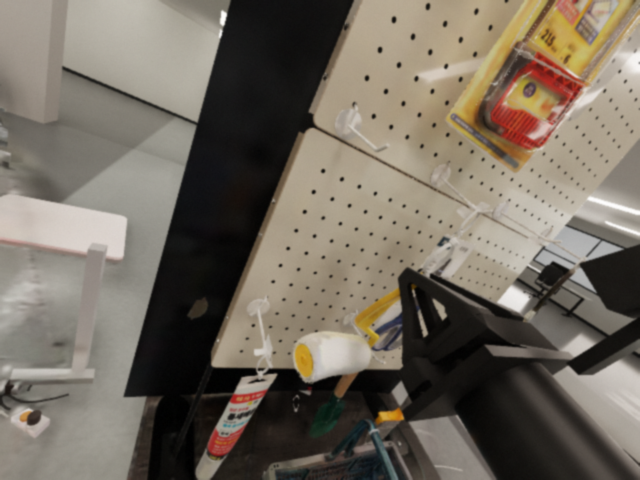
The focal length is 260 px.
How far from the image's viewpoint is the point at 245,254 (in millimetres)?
440

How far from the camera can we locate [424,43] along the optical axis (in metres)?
0.29

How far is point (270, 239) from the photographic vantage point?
1.141ft

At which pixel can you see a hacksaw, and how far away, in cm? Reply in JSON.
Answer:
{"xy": [563, 58], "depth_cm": 26.7}

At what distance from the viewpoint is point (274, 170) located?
37.1 cm

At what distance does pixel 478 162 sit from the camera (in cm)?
39.8

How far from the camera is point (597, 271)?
4.66 inches

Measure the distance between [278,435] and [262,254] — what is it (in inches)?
21.18

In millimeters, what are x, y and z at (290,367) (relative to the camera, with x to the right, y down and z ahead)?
(-56, 240, 491)

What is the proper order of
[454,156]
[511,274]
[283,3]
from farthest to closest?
[511,274] > [454,156] > [283,3]

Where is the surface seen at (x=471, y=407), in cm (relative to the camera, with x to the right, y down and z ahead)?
(8.2, 9.1, 14.1)

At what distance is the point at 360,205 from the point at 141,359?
521 millimetres

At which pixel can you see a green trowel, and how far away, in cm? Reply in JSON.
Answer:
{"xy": [325, 421], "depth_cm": 47.7}

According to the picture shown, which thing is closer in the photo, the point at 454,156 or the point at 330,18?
the point at 330,18

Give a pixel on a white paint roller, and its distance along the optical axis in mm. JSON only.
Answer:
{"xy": [336, 346], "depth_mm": 270}

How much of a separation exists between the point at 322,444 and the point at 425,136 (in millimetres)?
743

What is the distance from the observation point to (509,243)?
1.738 ft

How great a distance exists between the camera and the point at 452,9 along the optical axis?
284mm

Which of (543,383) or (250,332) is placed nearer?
(543,383)

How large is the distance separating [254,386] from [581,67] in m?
0.53

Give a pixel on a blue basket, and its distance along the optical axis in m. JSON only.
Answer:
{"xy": [383, 450], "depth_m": 0.434}
